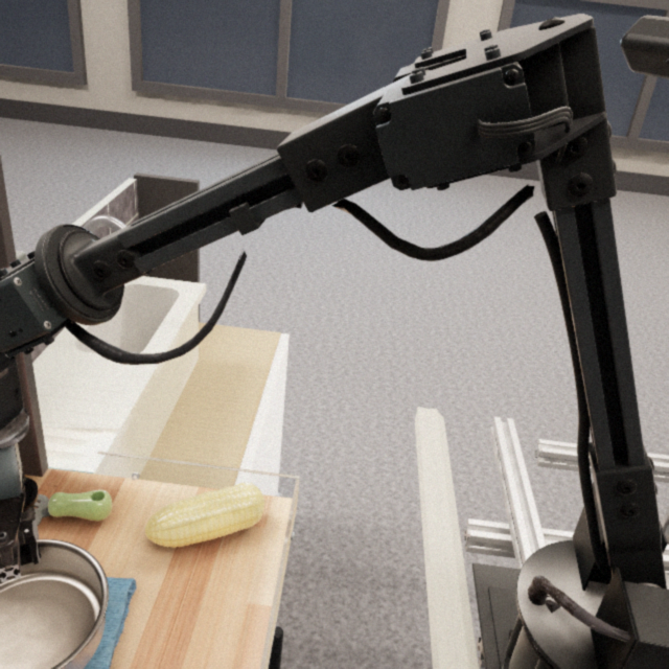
The distance between the lens and point (487, 358) is 1.833 m.
The z-distance from the camera to the yellow corn cob at pixel (236, 506) is 0.485 m.
In this image, the depth of point (213, 303) is roughly 1.954 m.
Seen from the camera, point (572, 393) lies at a depth of 1.716 m.
Along the camera's viewing axis, point (123, 483) is 0.536 m out.
Relative to the camera, point (582, 376) sits at a depth of 0.287 m.
